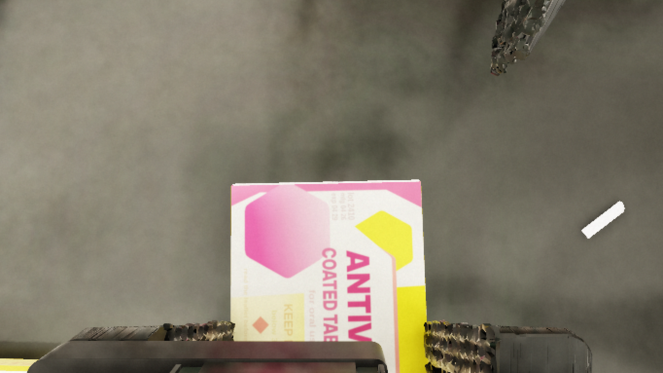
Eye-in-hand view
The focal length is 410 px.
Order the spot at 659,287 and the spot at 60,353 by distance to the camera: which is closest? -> The spot at 60,353 is in front.
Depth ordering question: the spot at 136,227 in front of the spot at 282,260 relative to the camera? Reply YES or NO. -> NO
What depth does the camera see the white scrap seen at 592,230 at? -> Close to 259 millimetres.
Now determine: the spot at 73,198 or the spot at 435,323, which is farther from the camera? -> Looks like the spot at 73,198.
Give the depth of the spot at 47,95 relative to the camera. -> It's roughly 261 millimetres from the lens.
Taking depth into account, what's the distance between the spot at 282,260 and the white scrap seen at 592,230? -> Around 211 millimetres.
